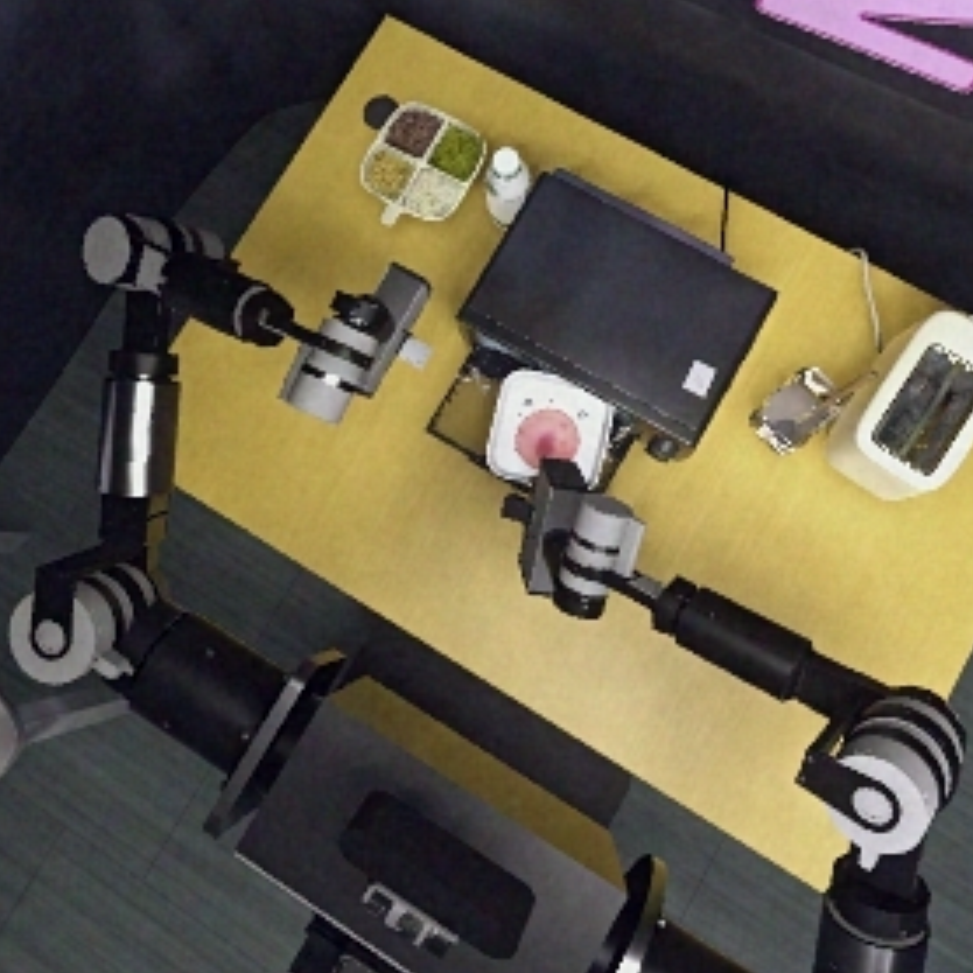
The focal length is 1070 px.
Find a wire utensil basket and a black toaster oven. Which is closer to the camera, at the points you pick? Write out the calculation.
Wire utensil basket: pixel (796, 393), depth: about 150.9 cm
Black toaster oven: pixel (635, 309), depth: about 135.9 cm
Comparison: 135.9 < 150.9
Answer: black toaster oven
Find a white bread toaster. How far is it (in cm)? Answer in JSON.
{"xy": [911, 414], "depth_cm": 139.9}
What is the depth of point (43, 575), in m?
1.082
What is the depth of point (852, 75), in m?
1.366
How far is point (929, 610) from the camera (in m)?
1.444
